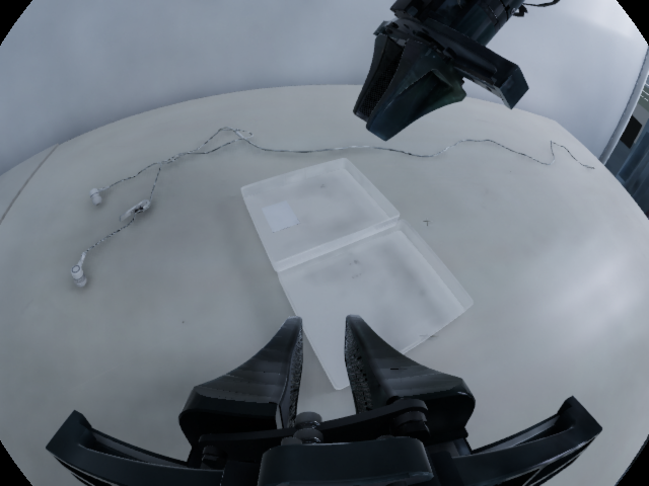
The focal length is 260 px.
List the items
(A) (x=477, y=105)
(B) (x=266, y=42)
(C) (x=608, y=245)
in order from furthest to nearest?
(A) (x=477, y=105) → (B) (x=266, y=42) → (C) (x=608, y=245)

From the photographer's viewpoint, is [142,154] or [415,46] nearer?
[415,46]

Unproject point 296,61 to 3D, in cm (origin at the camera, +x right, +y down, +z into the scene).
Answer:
(-5.2, -33.6, 40.2)

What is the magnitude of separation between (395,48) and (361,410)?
221mm

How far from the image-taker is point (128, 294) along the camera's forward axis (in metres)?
0.165

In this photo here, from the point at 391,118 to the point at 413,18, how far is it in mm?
76

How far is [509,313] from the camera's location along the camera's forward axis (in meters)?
0.164

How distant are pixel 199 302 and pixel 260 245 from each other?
0.210 ft

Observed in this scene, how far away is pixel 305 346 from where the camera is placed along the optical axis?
0.152 meters

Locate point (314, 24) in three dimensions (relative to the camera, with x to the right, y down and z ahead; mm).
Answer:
(-17, -385, 349)

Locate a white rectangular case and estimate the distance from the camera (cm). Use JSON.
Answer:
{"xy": [363, 261], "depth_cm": 19.0}

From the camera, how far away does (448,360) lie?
0.145m

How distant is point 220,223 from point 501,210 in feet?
0.928

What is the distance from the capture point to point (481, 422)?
0.117 meters

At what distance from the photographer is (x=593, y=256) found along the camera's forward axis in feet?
0.660

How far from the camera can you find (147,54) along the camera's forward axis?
31.5 cm

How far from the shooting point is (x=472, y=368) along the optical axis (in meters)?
0.141

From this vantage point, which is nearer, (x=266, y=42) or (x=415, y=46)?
(x=415, y=46)
